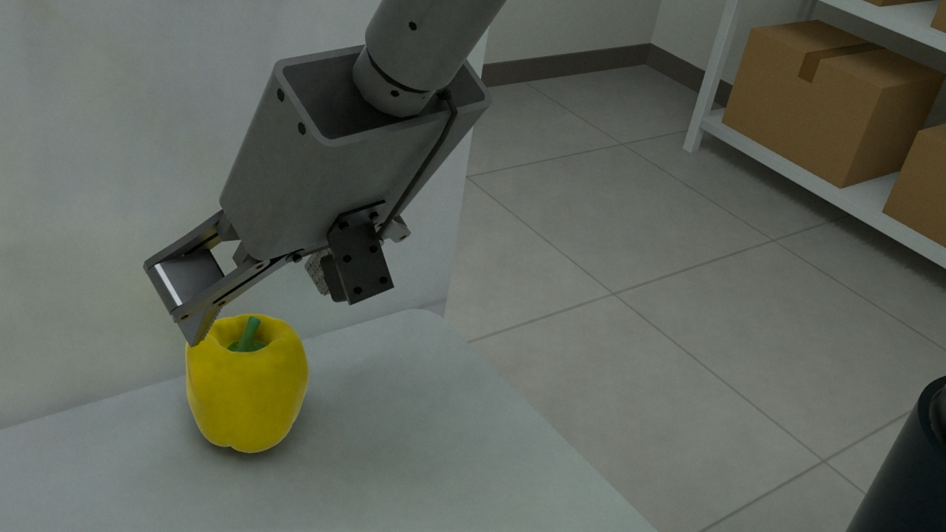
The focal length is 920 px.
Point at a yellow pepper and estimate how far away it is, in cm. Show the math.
Location: (261, 397)
Opposite edges: (245, 314), (249, 452)
Span in the image = √((249 − 245)² + (452 − 314)²) = 138 px
True span ≈ 8.6 cm
Distance = focal length × true span / span in the image = 920 × 8.6 / 138 = 57.3 cm
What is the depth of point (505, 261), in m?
2.189
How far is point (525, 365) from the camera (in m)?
1.874
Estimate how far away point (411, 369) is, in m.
0.668
